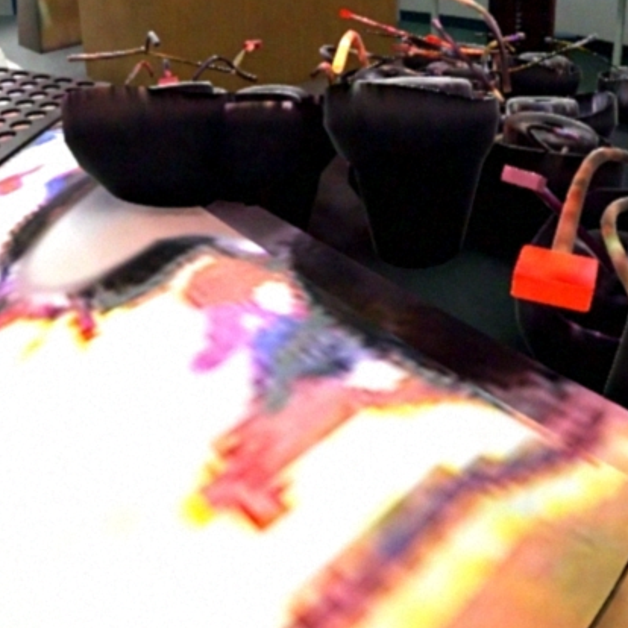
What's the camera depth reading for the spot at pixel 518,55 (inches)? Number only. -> 38.6
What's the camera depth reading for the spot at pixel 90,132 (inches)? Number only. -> 6.6
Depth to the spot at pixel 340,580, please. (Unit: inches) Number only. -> 3.2
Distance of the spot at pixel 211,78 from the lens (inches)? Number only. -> 17.2
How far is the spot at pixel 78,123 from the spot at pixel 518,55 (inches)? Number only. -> 41.8
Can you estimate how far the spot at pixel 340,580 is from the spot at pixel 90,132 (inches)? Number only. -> 6.2
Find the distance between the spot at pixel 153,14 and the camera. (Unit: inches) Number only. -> 15.3
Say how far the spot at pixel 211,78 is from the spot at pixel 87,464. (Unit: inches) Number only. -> 16.1
